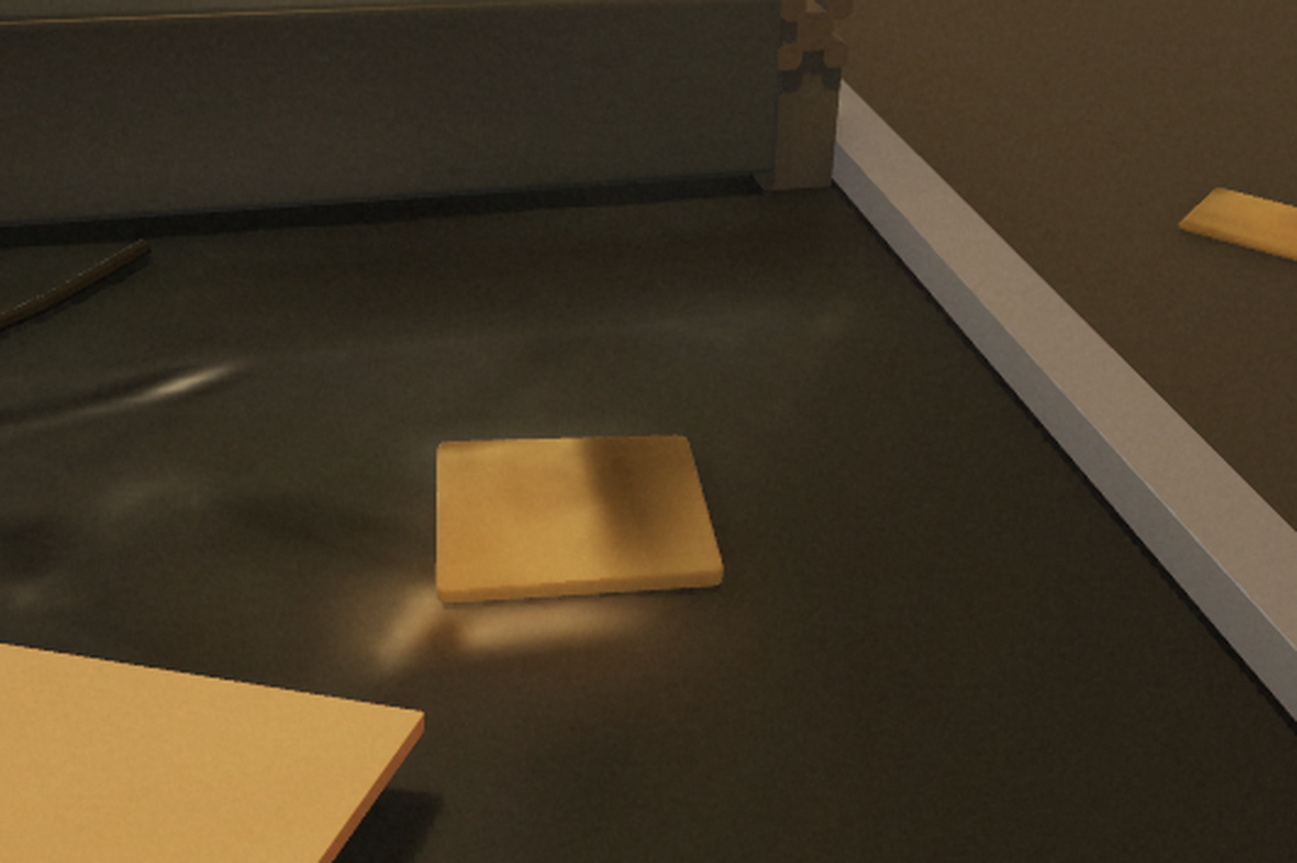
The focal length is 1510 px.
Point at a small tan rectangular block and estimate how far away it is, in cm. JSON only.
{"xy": [540, 549], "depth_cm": 27.2}
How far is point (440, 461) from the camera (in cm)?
29.5
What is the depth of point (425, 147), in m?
0.385
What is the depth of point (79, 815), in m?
0.181
